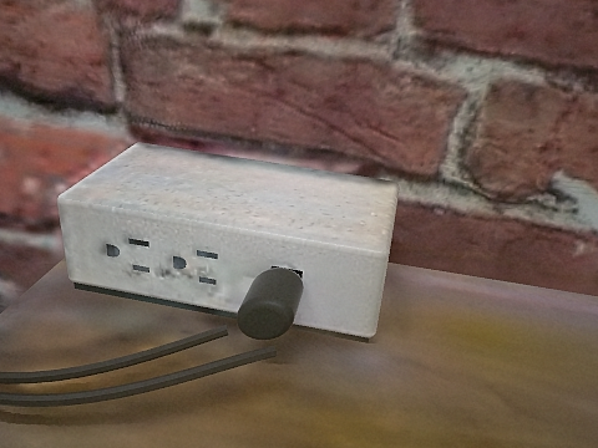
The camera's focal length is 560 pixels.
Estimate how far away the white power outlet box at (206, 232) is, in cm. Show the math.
Actual size ~ 13.6 cm
Opposite edges: (58, 208), (387, 263)
Apparent size = sqrt((387 - 58)**2 + (263 - 208)**2) = 334 px
Depth = focal length * actual size / apparent size = 560 * 13.6 / 334 = 22.8 cm
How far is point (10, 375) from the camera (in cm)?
18.9
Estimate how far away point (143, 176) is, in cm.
25.2
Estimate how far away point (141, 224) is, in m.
0.226
